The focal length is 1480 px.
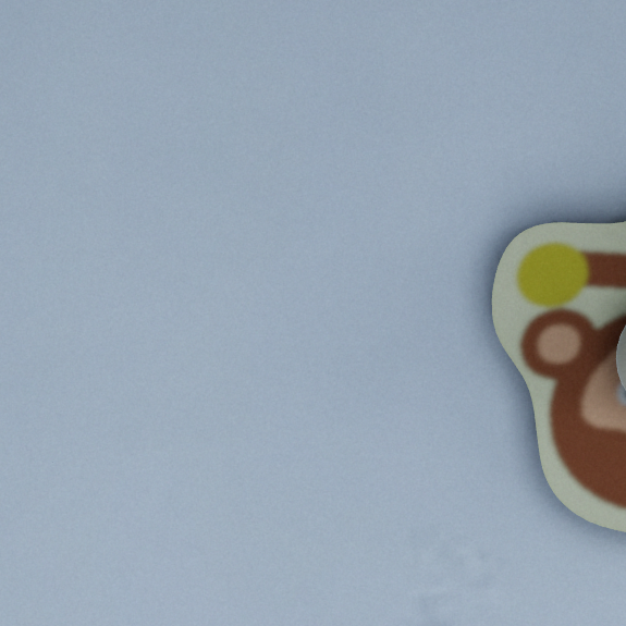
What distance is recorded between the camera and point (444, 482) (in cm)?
16.4

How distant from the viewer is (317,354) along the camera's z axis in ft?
0.555

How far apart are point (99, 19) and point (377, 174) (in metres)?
0.039

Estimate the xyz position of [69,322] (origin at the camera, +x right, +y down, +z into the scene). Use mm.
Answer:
(-29, 1, 177)

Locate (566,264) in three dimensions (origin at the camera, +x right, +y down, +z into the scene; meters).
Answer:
(0.027, -0.005, 0.161)

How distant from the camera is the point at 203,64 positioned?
0.176 meters

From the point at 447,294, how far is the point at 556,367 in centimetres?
1.5

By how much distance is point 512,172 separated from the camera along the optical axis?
0.166m

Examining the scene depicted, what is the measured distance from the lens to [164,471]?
0.564ft

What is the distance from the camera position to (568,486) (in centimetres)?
15.8

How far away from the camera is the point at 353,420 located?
0.167 m

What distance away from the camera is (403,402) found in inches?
6.55

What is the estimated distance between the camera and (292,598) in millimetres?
167

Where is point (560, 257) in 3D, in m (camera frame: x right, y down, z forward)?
(0.026, -0.006, 0.161)
